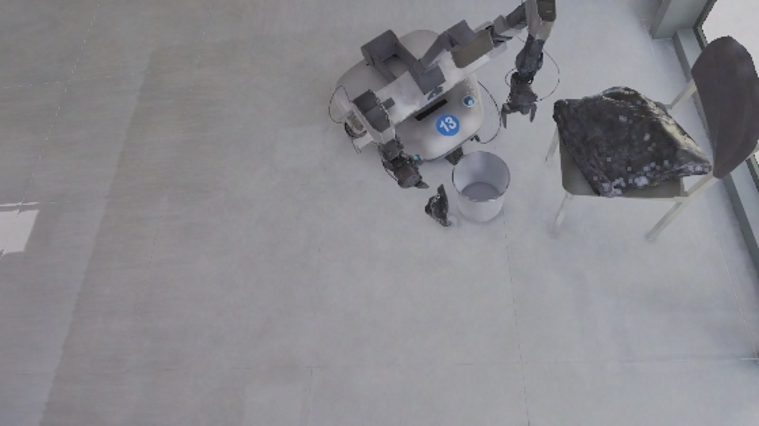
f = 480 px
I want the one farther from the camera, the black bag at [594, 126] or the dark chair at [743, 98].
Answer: black bag
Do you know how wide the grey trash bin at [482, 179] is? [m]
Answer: 0.22
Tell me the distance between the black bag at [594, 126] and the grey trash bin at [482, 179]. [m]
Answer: 0.58
